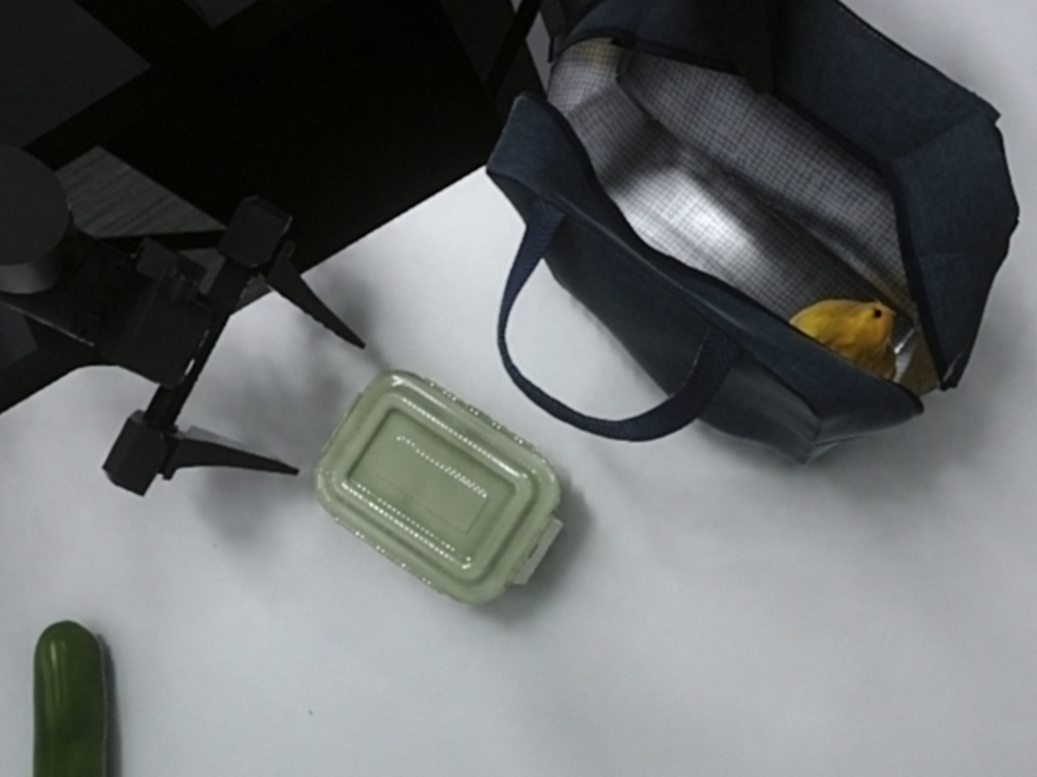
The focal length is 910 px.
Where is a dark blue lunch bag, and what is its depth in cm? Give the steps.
Location: (812, 165)
Edge pixels: (488, 176), (1009, 244)
Span in the image = √((1009 − 488)² + (244 − 176)²) = 525 px
Real span ≈ 25.3 cm
Depth = focal length × real span / span in the image = 910 × 25.3 / 525 = 43.9 cm
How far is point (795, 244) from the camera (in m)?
0.58
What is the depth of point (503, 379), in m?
0.60
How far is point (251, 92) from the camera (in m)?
0.76
